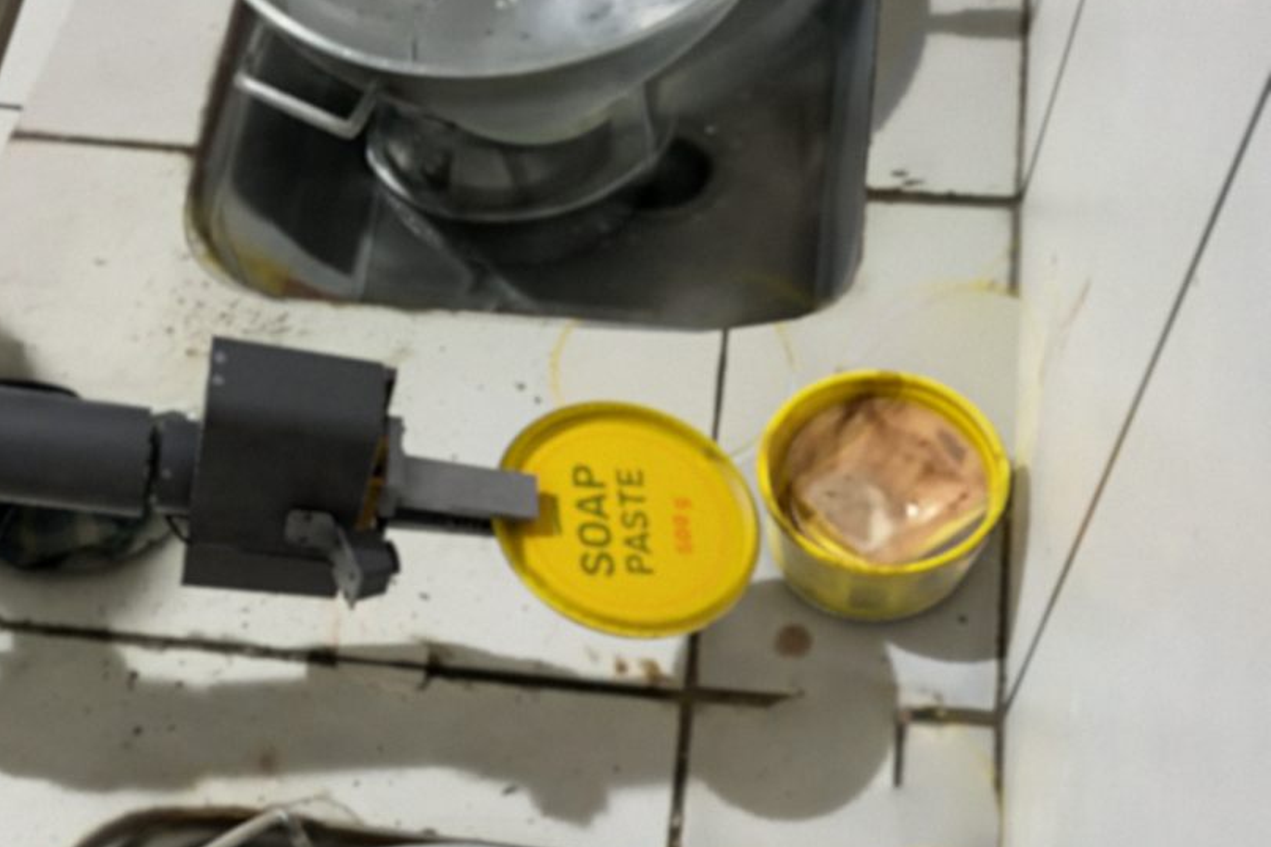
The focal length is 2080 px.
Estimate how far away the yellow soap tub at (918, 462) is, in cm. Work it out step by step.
True span ≈ 12.5 cm
Edge pixels: (863, 370), (910, 613)
Span in the image = √((910 - 863)² + (613 - 370)²) = 248 px
Distance = focal length × true span / span in the image = 2080 × 12.5 / 248 = 104.8 cm
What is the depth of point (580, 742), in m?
1.019
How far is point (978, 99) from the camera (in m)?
1.209
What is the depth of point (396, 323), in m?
1.145
